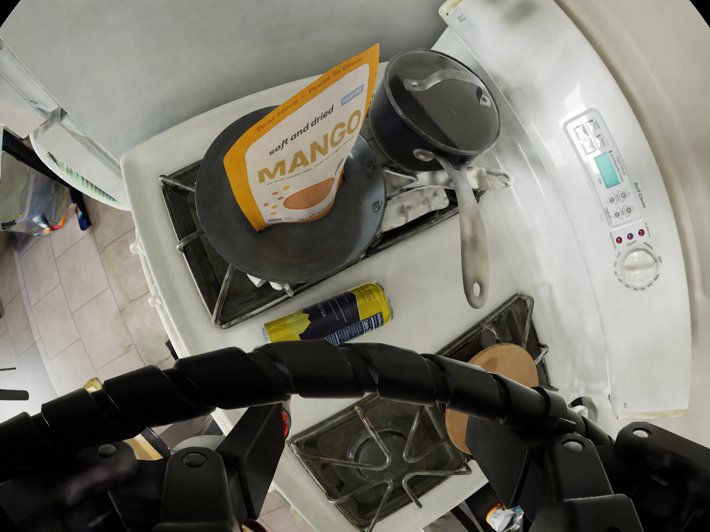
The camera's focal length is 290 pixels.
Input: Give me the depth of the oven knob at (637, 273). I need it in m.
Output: 0.248m
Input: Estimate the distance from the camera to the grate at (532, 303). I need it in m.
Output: 0.414m
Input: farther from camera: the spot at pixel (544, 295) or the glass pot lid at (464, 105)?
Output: the spot at pixel (544, 295)
